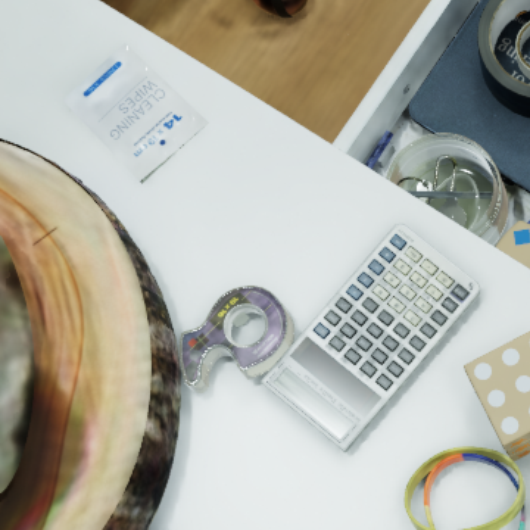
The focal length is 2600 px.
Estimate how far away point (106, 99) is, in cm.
168.4
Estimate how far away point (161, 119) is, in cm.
167.7
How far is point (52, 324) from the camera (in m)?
1.576
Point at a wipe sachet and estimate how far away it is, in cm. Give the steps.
Location: (105, 102)
Edges: (102, 142), (166, 82)
Size in pixels = √((166 - 102)² + (142 - 82)²) = 88 px
True size ≈ 5.6 cm
Distance = focal length · true size / size in pixels = 2600 · 5.6 / 88 = 165.5 cm
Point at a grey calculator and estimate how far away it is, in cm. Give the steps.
Location: (348, 389)
Edges: (303, 416), (441, 254)
Size in pixels = √((441 - 303)² + (416 - 254)²) = 213 px
True size ≈ 13.3 cm
Distance = focal length · true size / size in pixels = 2600 · 13.3 / 213 = 162.3 cm
